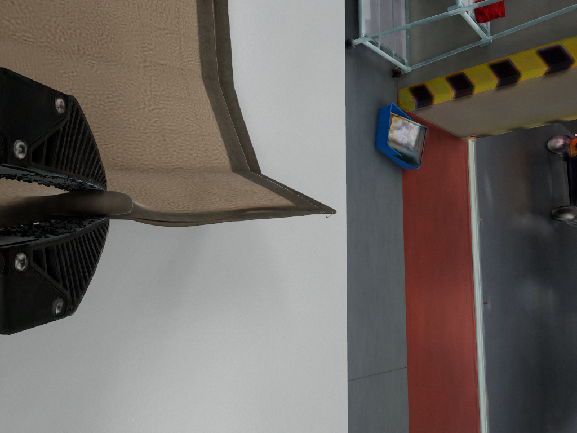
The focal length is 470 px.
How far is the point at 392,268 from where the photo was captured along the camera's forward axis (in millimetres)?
2104

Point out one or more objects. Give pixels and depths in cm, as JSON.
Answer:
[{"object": "rack", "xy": [393, 31], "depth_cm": 183.4}, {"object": "blue bin", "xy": [385, 146], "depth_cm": 204.5}]

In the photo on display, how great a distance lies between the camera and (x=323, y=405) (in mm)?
471

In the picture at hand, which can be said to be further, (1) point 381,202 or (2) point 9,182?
(1) point 381,202

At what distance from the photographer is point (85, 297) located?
1.014 feet

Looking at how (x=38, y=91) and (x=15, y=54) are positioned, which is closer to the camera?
(x=38, y=91)

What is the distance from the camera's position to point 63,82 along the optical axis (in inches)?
11.67

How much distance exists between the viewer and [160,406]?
1.122ft

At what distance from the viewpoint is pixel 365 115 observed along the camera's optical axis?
80.70 inches

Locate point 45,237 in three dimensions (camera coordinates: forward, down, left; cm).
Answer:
(14.4, 0.7, 7.5)

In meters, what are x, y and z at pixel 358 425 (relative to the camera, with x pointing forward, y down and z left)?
(1.820, 0.810, -0.270)

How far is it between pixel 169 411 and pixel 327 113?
333 millimetres

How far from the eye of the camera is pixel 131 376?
327 millimetres

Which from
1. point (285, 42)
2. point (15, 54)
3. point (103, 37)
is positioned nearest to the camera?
point (15, 54)

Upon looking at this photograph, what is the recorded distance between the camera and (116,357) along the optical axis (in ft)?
1.053

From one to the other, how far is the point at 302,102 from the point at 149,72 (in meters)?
0.180

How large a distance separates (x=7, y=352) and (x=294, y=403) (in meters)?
0.258

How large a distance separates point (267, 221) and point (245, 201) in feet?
0.455
